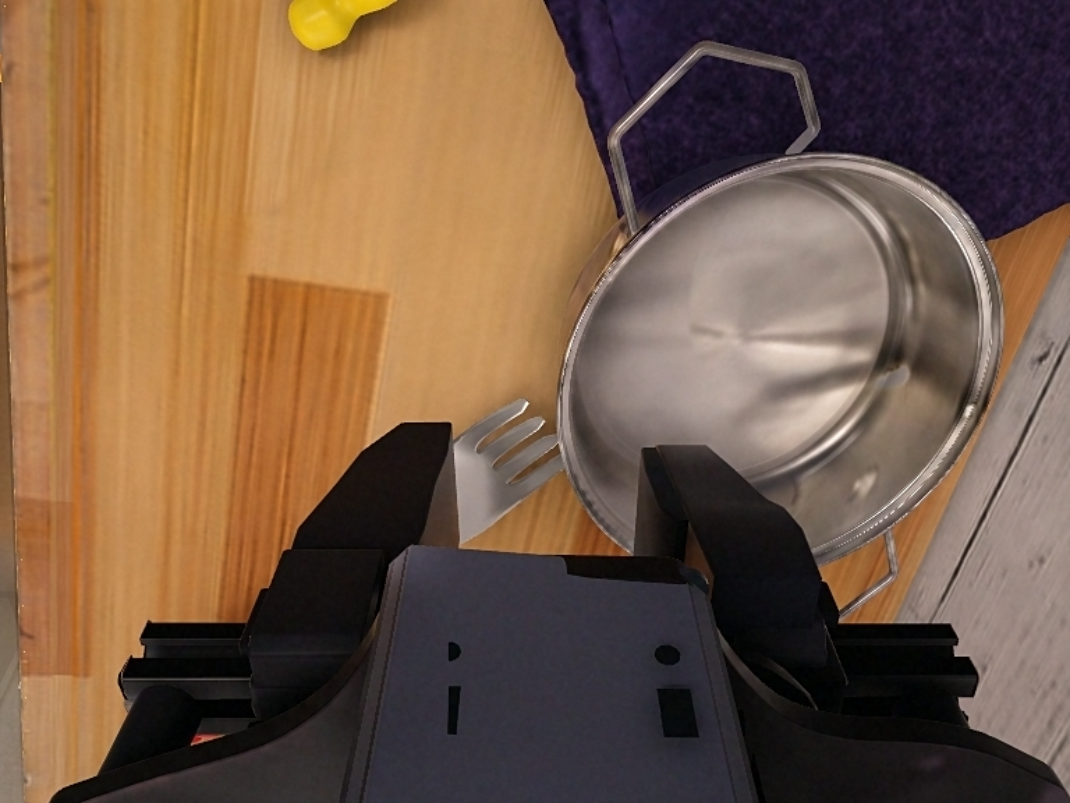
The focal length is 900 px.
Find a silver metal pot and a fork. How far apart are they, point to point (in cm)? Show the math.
Silver metal pot: pixel (750, 282), depth ≈ 21.8 cm
Fork: pixel (493, 495), depth ≈ 23.7 cm
Difference in the image plane ≈ 8.3 cm
Depth difference = 23.7 − 21.8 = 1.9 cm
Distance = √(difference in the image plane² + depth difference²) = √(8.3² + 1.9²) = 8.5 cm
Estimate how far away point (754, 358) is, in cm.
22.8
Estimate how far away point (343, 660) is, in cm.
9.8
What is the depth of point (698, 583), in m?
0.075
